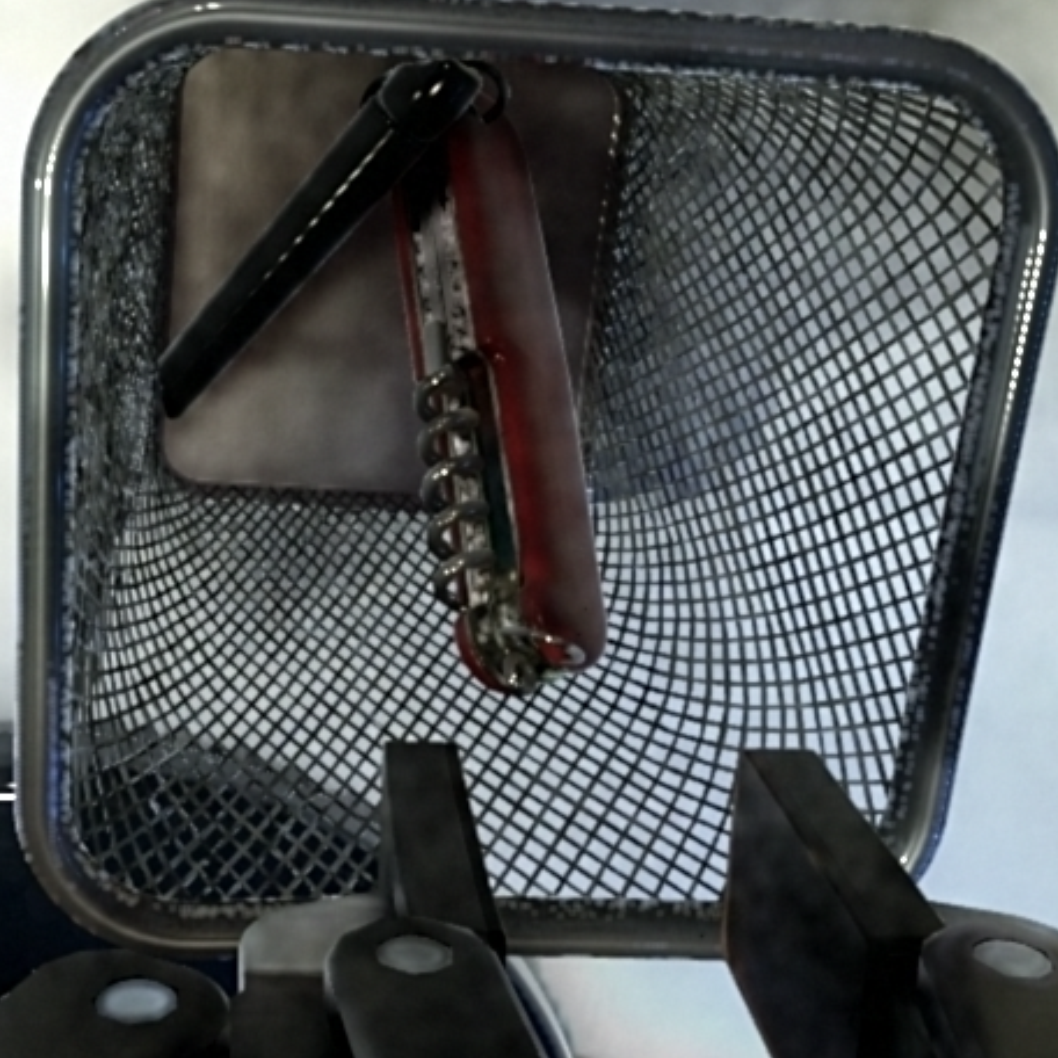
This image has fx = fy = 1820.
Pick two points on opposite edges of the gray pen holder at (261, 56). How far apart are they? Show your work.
True size ≈ 9.7 cm
Opposite edges: (16, 454), (1020, 483)
Size in pixels = √((1020 - 16)² + (483 - 454)²) = 1004 px
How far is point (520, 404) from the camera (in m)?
0.233
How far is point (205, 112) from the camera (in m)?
0.266
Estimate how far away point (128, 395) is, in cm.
24.4
